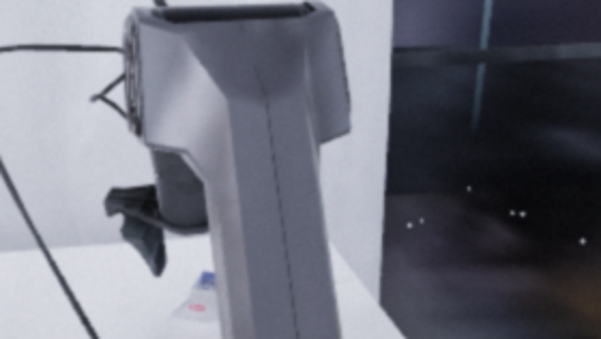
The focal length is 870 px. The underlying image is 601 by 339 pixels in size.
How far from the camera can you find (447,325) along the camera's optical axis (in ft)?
7.56

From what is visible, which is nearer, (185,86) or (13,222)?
(185,86)

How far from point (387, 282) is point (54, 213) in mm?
1556

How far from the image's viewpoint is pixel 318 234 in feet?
1.07

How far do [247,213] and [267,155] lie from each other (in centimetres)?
2.4

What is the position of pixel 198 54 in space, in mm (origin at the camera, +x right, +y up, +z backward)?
(-42, 47, -357)

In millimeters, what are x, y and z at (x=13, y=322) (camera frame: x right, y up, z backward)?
(-282, -151, -836)

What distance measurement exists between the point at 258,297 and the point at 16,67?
793mm

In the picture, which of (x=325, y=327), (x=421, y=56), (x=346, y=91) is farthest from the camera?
(x=421, y=56)

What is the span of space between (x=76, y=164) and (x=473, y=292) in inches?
64.40

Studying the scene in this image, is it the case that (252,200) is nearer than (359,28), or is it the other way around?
(252,200)

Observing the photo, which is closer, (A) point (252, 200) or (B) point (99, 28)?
(A) point (252, 200)

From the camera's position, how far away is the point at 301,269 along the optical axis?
322 mm

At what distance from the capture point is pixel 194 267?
0.97 m

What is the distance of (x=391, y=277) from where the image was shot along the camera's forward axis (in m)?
2.55

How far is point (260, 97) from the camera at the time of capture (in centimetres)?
33.8

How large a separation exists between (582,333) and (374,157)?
1352 mm

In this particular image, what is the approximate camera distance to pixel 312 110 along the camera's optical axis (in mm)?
359

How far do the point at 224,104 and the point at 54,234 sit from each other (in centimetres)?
83.2

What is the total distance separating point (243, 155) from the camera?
1.081 ft

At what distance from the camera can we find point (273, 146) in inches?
13.09

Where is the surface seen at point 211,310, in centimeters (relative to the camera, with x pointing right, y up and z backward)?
(-8.1, -12.9, -79.2)

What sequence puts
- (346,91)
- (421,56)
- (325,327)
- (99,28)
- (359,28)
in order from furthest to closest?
(421,56) > (359,28) > (99,28) > (346,91) > (325,327)
